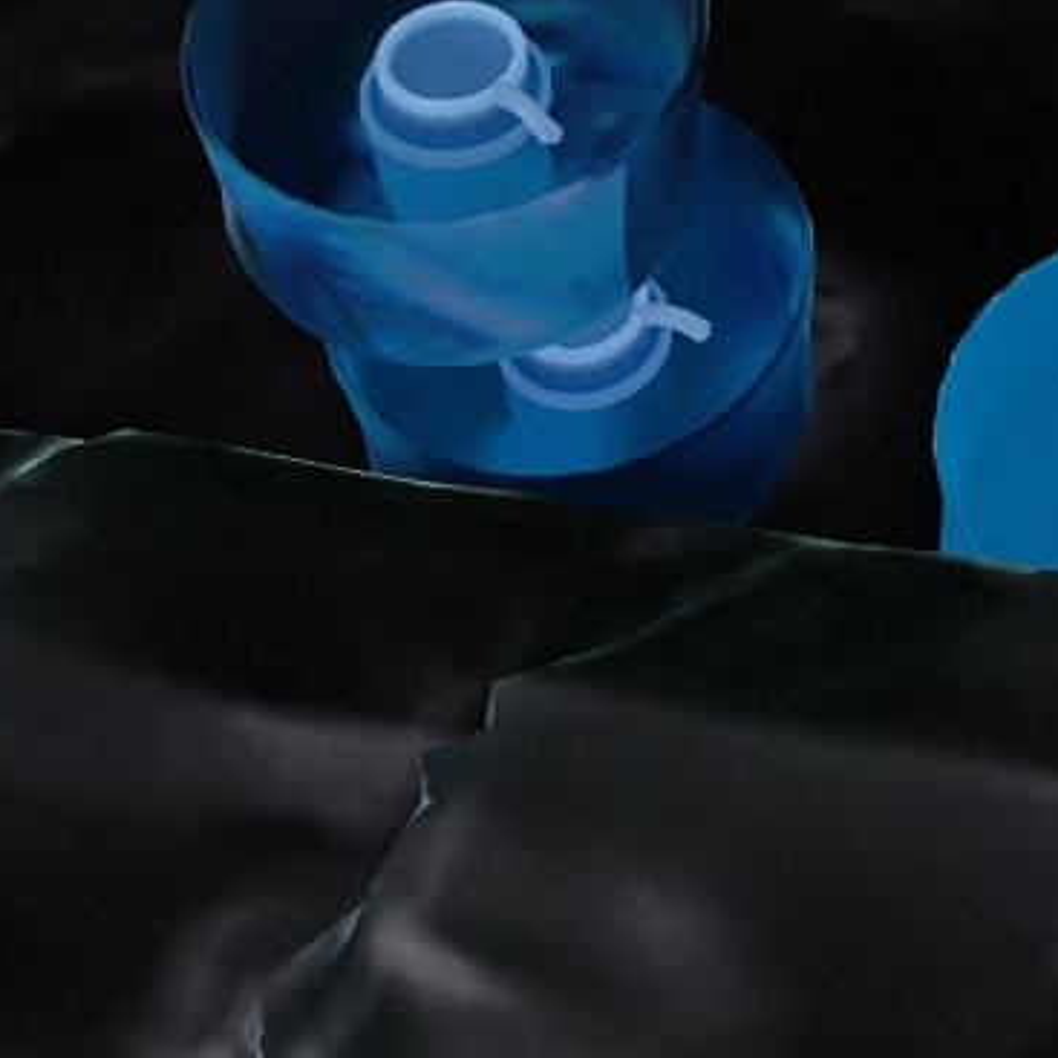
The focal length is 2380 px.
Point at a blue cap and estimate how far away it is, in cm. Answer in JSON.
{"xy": [402, 47], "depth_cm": 25.5}
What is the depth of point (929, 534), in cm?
26.7
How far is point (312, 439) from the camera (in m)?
0.279
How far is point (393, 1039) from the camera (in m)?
0.147
